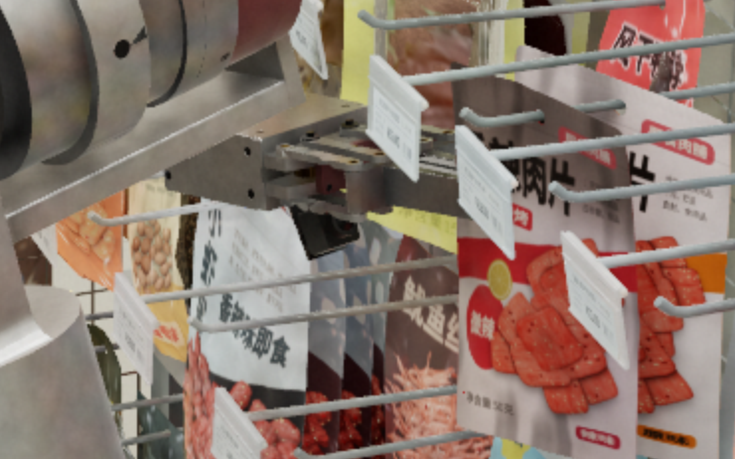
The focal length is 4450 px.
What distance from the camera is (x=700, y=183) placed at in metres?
2.14

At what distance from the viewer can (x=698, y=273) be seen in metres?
2.22

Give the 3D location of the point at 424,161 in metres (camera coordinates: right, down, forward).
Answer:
(0.029, -0.035, 2.294)

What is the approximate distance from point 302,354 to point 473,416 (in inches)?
20.22

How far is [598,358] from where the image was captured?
7.294ft

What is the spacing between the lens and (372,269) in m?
2.68

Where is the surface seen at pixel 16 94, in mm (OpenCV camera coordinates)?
(-117, -45, 1481)

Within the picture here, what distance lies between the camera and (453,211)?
2.26 m

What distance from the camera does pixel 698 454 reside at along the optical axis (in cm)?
226.1

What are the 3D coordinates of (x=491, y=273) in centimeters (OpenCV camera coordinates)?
(6.3, 2.2, 227.4)

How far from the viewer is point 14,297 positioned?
1.50 meters

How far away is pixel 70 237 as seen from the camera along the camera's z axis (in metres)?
3.17

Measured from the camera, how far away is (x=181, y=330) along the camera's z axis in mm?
3045
